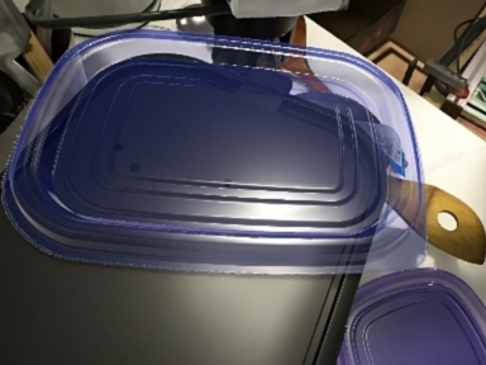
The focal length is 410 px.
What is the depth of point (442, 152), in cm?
52.4
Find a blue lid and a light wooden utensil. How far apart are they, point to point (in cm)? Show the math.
Blue lid: at (153, 152), depth ≈ 15.9 cm
Light wooden utensil: at (467, 221), depth ≈ 38.8 cm
Offset across the image ≈ 22.0 cm
Depth offset = 38.8 - 15.9 = 22.9 cm
Straight-line distance = √(offset across the image² + depth offset²) = √(22.0² + 22.9²) = 31.8 cm
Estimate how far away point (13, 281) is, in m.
0.130
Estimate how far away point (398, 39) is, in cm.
210.4
